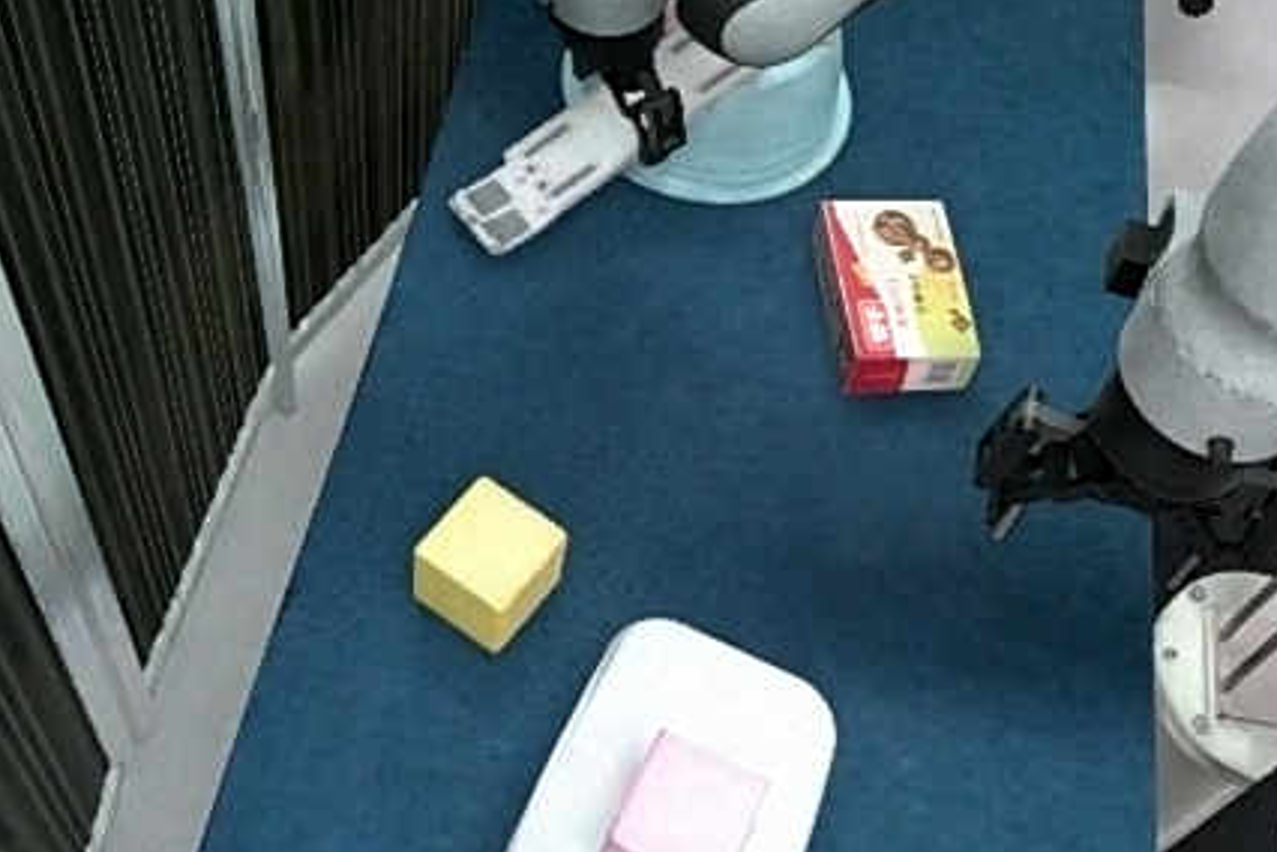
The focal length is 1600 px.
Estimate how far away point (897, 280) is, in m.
1.236
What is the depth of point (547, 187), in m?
1.218
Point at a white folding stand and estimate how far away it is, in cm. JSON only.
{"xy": [532, 187], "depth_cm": 121.9}
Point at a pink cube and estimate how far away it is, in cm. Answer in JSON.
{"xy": [690, 829], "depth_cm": 85.7}
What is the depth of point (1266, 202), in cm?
57.5
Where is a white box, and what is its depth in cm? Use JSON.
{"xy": [637, 679], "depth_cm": 97.2}
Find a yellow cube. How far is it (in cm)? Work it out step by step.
Position in the image: (502, 547)
Edges: (447, 620), (528, 507)
Size in the image = sqrt((528 - 447)**2 + (620 - 507)**2) = 139 px
Physical size ~ 9.5 cm
Depth = focal length * physical size / size in the image = 1600 * 9.5 / 139 = 109.4 cm
